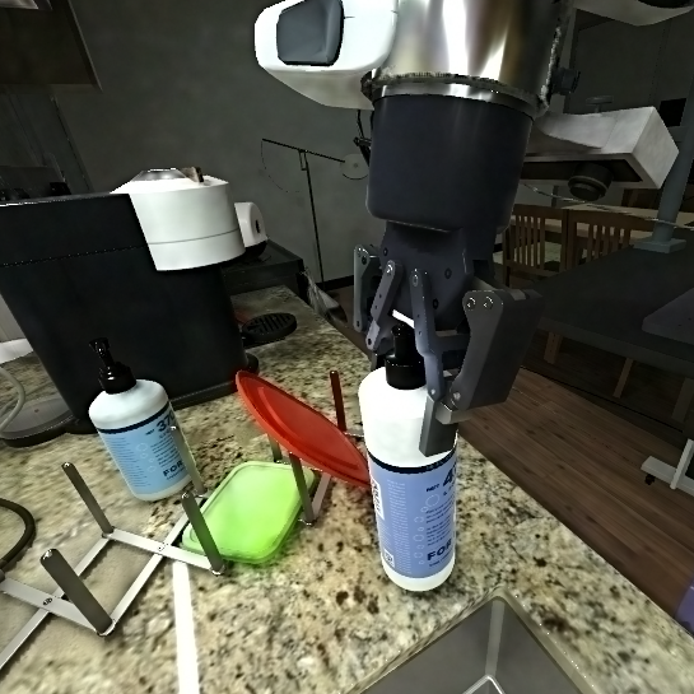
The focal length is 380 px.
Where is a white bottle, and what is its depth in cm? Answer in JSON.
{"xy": [390, 411], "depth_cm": 21.4}
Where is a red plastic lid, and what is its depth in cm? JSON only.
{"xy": [274, 414], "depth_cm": 34.1}
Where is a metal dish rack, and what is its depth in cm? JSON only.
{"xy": [96, 619], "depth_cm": 28.5}
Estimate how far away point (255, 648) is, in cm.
28.3
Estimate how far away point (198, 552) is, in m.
0.343
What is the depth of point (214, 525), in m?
0.365
